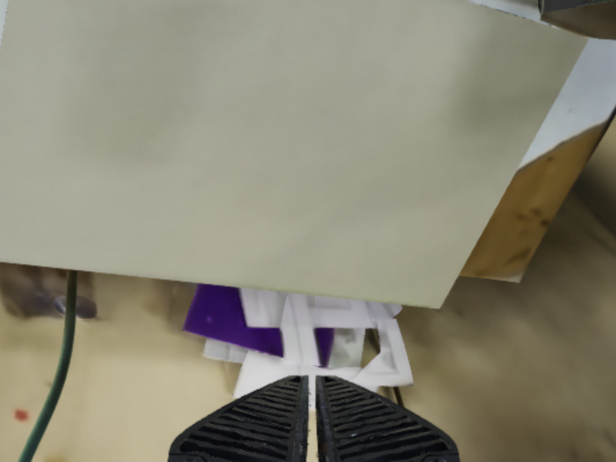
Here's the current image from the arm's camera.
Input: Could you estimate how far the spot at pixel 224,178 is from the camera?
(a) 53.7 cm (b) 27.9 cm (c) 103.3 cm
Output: b
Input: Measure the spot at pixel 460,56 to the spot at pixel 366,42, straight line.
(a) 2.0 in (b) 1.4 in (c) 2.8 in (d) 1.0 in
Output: b
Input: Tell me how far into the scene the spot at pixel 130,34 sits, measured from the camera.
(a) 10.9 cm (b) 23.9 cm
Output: b
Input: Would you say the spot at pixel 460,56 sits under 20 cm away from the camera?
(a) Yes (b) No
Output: b
